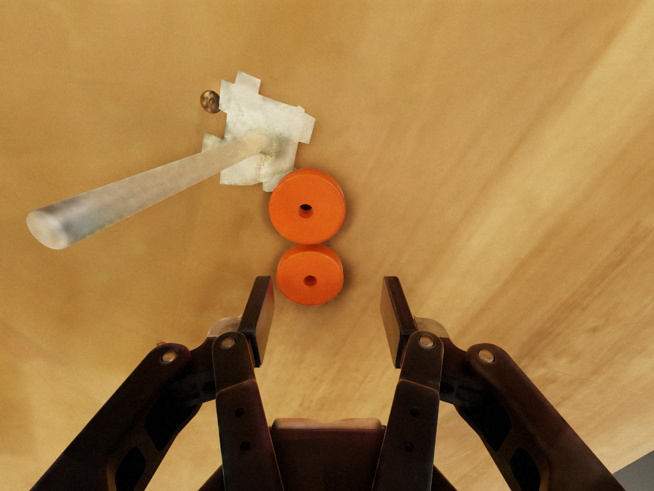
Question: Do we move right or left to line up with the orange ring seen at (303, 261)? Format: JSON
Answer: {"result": "left"}

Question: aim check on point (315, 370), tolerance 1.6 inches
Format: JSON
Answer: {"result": false}

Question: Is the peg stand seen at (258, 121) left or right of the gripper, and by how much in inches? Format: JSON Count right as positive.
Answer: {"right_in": -1.2}

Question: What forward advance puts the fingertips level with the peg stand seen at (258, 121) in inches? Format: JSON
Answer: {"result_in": 0.7}

